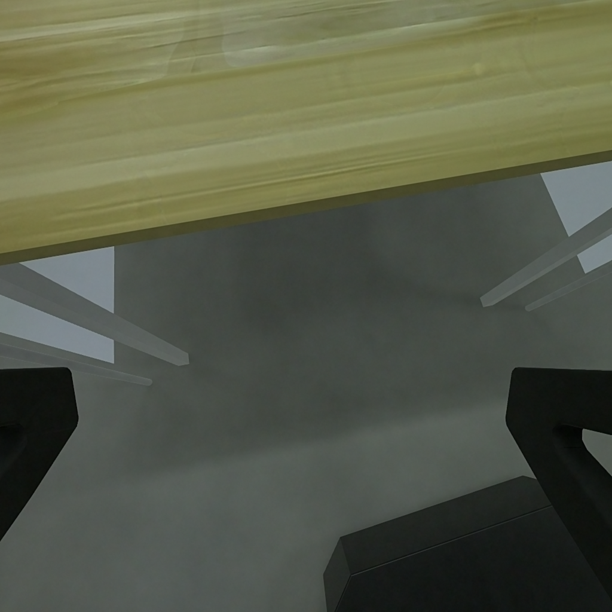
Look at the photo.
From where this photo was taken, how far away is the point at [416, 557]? Around 64 cm.
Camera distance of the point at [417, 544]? Around 67 cm.
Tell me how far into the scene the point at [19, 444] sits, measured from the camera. Around 7 cm.
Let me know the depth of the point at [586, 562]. Around 64 cm.
